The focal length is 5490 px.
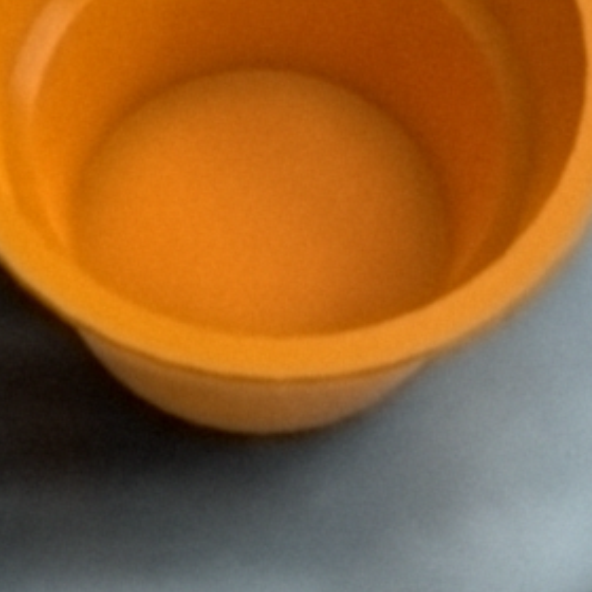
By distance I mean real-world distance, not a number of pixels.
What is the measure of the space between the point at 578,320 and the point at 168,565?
0.182 ft

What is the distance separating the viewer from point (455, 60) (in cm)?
60.9

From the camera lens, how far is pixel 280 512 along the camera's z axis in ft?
2.001

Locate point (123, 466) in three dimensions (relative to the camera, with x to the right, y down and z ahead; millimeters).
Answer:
(-19, 19, 612)

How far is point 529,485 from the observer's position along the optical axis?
61.2 centimetres

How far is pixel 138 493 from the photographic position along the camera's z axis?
0.610 meters

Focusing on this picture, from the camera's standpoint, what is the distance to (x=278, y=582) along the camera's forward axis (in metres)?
0.606

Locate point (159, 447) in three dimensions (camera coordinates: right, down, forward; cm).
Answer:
(-1.5, 1.7, 61.3)

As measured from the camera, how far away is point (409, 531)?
1.999 feet

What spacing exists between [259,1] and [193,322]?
3.7 cm

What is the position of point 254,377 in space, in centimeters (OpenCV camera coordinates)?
(-0.4, 0.8, 56.5)

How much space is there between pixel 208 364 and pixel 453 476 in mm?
56

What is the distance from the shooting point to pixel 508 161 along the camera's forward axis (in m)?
0.598

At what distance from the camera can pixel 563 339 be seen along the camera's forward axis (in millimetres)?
621

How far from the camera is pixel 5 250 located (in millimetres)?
569

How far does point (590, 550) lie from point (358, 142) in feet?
0.179
